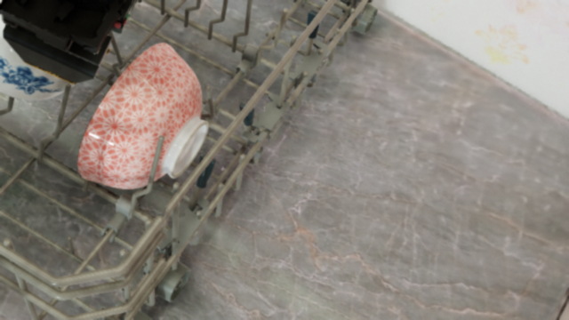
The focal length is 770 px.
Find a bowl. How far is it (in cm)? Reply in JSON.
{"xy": [137, 93], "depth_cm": 52.0}
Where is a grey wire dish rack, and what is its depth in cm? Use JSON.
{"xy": [162, 281], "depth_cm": 56.3}
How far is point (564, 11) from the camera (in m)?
0.672
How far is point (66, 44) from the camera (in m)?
0.445
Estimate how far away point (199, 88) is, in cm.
56.9
